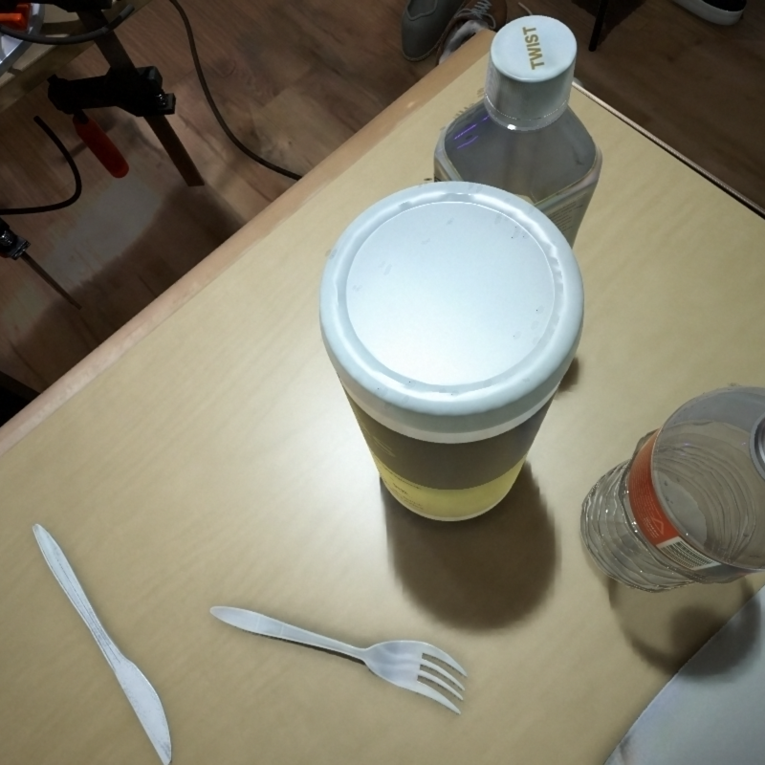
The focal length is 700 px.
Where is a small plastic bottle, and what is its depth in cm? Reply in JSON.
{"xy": [637, 531], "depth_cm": 29.1}
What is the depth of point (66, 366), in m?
1.350
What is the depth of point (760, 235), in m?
0.433
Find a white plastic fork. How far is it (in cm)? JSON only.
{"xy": [391, 656], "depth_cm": 38.1}
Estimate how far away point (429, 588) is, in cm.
39.3
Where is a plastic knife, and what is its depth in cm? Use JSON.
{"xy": [132, 684], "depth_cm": 39.7}
